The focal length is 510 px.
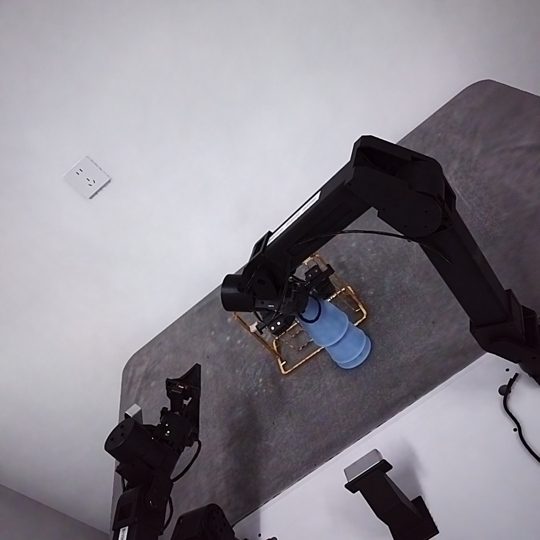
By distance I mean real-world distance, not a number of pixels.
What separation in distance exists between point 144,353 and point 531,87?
1.428m

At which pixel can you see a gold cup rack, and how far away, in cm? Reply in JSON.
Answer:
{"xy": [246, 326], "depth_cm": 112.9}

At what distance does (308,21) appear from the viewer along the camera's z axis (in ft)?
4.229

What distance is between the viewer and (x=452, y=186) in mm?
1196

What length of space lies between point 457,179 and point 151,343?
103.6 centimetres

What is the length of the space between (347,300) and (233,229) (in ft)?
1.634

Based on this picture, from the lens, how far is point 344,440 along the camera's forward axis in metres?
0.930

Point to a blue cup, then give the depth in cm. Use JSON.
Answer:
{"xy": [344, 345], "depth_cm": 99.8}

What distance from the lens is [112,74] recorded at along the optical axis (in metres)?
1.256

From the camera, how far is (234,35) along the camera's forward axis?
4.163ft

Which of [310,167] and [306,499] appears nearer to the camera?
[306,499]

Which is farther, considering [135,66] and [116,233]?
[116,233]

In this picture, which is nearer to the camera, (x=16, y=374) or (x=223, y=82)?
(x=223, y=82)

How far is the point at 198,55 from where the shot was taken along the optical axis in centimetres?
127.5

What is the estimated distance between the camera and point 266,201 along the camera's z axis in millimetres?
1508

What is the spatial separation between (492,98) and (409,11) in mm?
313

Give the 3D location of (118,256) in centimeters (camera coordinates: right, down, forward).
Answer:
(-44.4, -4.1, 149.6)

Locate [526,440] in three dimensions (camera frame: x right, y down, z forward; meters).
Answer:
(0.365, 0.243, 0.725)

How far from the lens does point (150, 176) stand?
139.9cm
